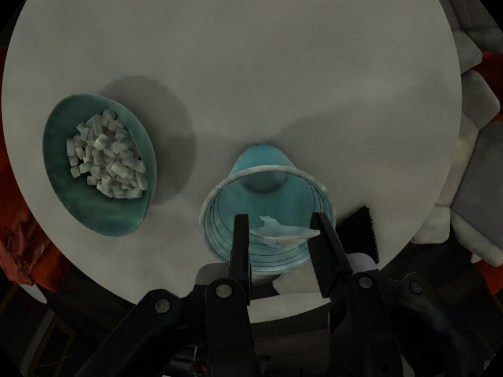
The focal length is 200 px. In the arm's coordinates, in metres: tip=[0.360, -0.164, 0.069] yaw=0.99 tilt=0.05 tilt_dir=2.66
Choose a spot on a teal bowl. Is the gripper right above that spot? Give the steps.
Teal bowl: at (99, 205)
Going straight down, the gripper lands at: (264, 147)
Error right in the image: about -0.231 m
Error up in the image: about -0.067 m
Image right, in the arm's axes = (cos(yaw), sin(yaw)) = (cos(0.99), sin(0.99)) = (0.549, 0.836)
Image up, in the arm's axes = (-sin(yaw), cos(yaw)) = (-0.836, 0.549)
Move = error right * image right + error up * image up = -0.231 * (0.549, 0.836) + (-0.067) * (-0.836, 0.549) = (-0.071, -0.230) m
New position = tip + move = (0.360, -0.164) + (-0.071, -0.230) = (0.289, -0.394) m
Distance to move = sqrt((-0.071)^2 + (-0.230)^2) = 0.241 m
Lined up (within 0.02 m)? 0.241 >= 0.02, so no
